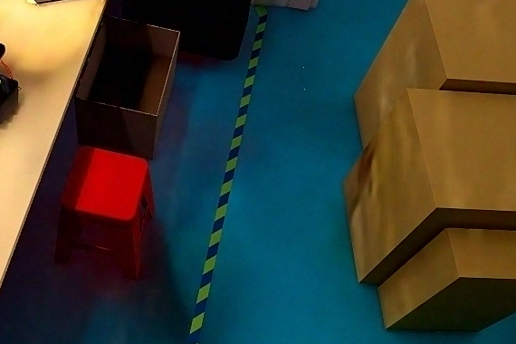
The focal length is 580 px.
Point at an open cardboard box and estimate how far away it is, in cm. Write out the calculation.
Position in the image: (100, 128)
Edges: (81, 76), (169, 96)
Apparent size = √((169 - 81)² + (96 - 76)²) = 90 px
Actual size ≈ 41.9 cm
Distance = focal length × actual size / apparent size = 580 × 41.9 / 90 = 270.0 cm
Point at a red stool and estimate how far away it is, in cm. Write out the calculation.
Position in the image: (99, 183)
Edges: (96, 252), (119, 153)
Apparent size = √((119 - 96)² + (252 - 153)²) = 102 px
Actual size ≈ 40.8 cm
Distance = focal length × actual size / apparent size = 580 × 40.8 / 102 = 232.0 cm
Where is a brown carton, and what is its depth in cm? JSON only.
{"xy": [442, 19], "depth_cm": 230.6}
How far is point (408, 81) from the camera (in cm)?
245.8
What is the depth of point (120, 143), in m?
2.67
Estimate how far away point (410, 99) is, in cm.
215.6
